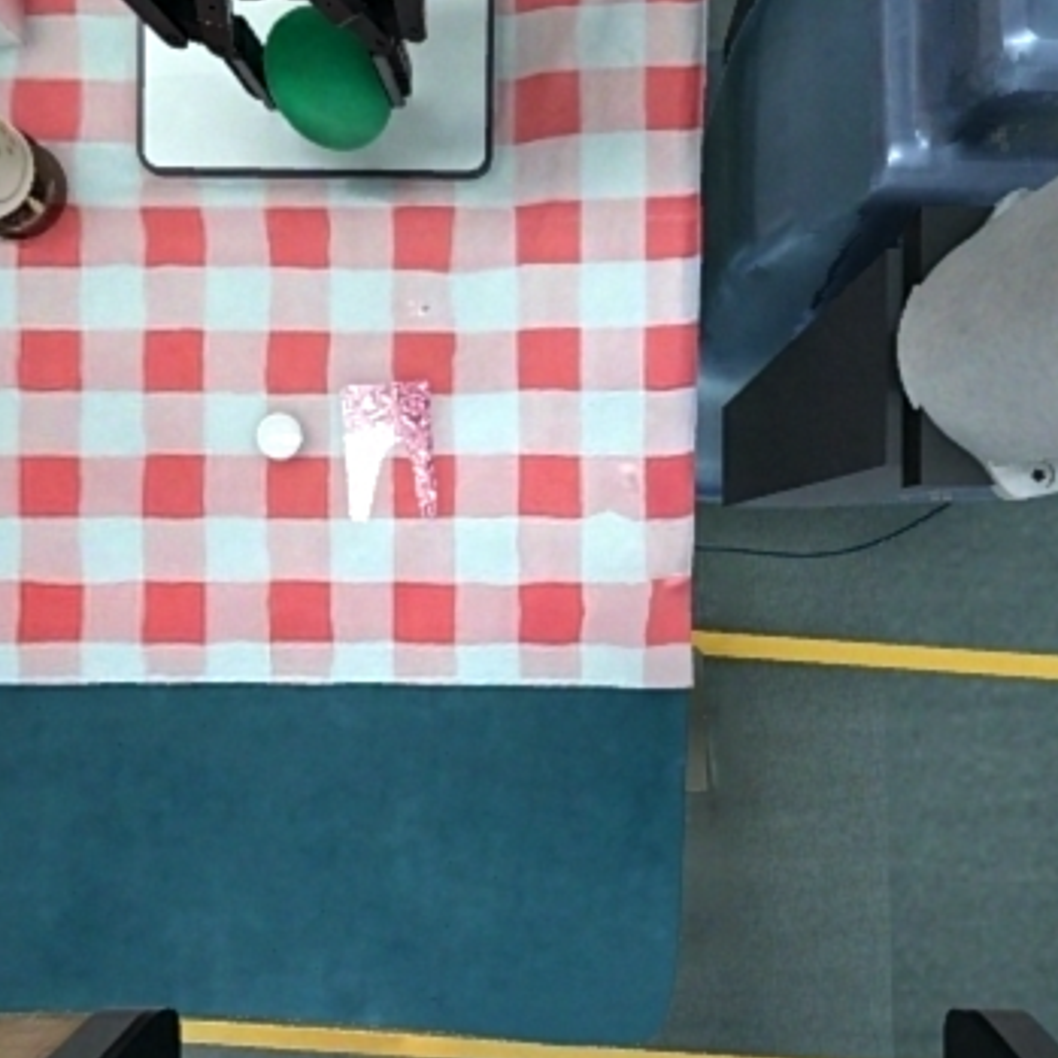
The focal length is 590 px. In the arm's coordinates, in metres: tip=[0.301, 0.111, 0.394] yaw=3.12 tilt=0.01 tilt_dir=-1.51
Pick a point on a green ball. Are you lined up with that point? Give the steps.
Green ball: pixel (350, 98)
Spot straight below the gripper: (576, 638)
Offset right in the picture ≈ -0.114 m
Offset up in the picture ≈ 0.289 m
Picture right, in the arm's axes = (cos(yaw), sin(yaw)) = (cos(3.12), sin(3.12)) = (-1.000, 0.022)
Picture up, in the arm's axes = (-sin(yaw), cos(yaw)) = (-0.022, -1.000)
Move = offset right · picture right + offset up · picture up = -0.114 · (-1.000, 0.022) + 0.289 · (-0.022, -1.000) = (0.108, -0.292) m
Target = tip + move = (0.301, 0.111) + (0.108, -0.292) = (0.409, -0.181) m
Distance to move = √(0.108² + (-0.292)²) = 0.311 m
Lined up (within 0.02 m)? 0.311 ≥ 0.02, so no
